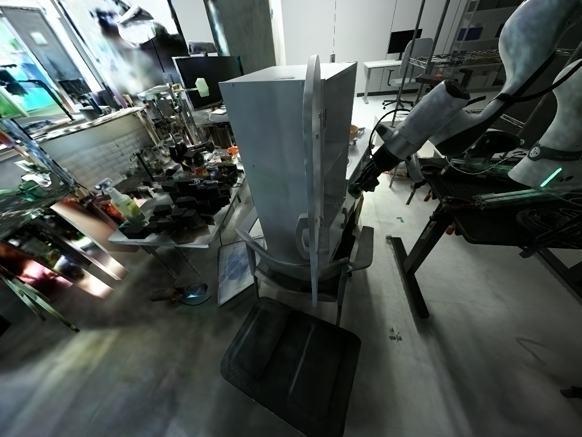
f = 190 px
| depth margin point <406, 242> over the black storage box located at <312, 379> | 80.4 cm |
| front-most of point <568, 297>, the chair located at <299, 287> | The chair located at <299, 287> |
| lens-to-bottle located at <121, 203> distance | 105.1 cm |
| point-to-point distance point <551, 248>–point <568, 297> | 42.6 cm |
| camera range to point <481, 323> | 114.1 cm |
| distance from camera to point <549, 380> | 94.2 cm |
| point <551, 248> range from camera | 145.0 cm |
